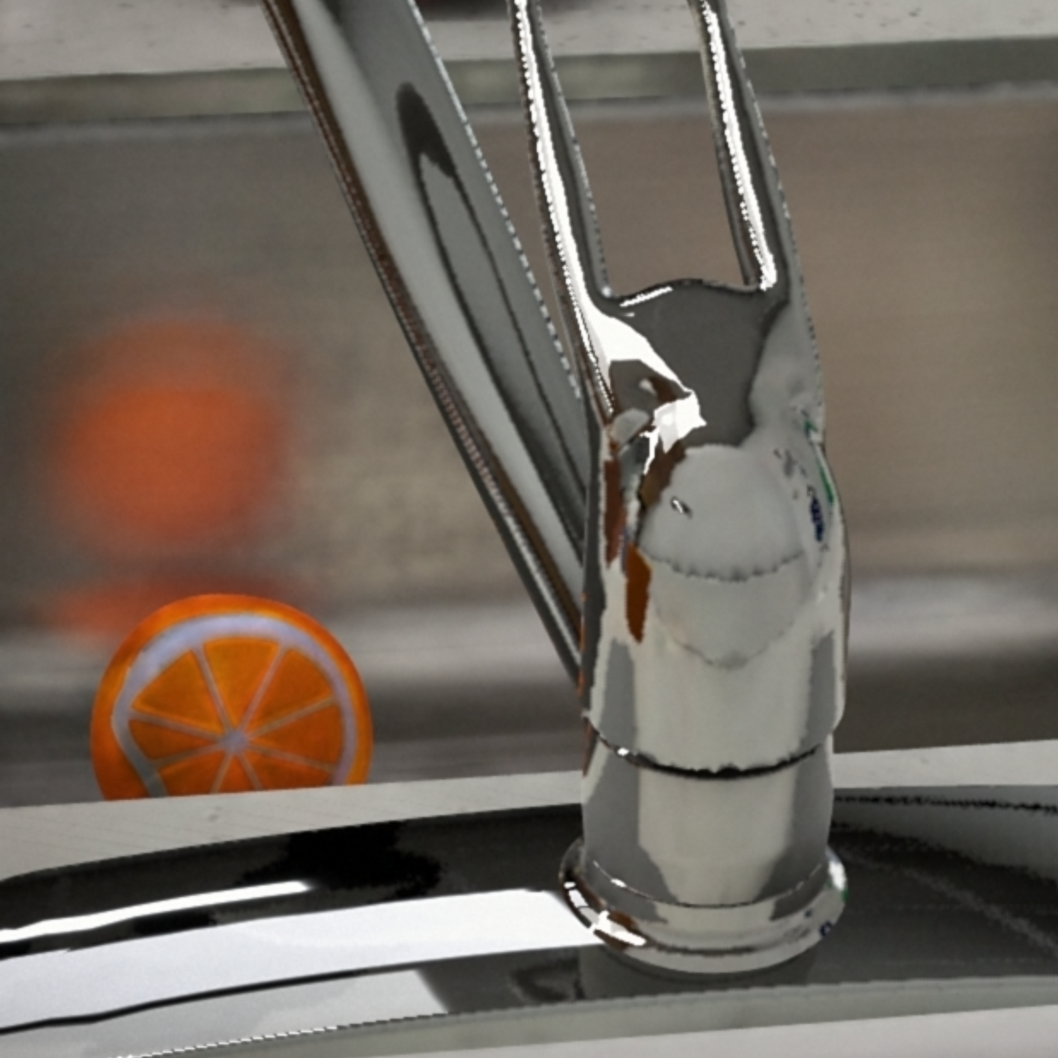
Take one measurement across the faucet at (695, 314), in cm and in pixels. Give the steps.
Real size ≈ 3.8 cm
Opposite edges: (564, 328), (808, 302)
Size in the image = √((808 − 564)² + (328 − 302)²) = 245 px
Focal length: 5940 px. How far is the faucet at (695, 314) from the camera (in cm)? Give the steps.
Depth = focal length × real size / size in the image = 5940 × 3.8 / 245 = 92.1 cm
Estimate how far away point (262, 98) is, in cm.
121.1
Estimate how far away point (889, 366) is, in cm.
127.3
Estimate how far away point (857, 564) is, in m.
1.295
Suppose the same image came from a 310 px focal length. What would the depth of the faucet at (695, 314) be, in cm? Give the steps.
Depth = focal length × real size / size in the image = 310 × 3.8 / 245 = 4.8 cm
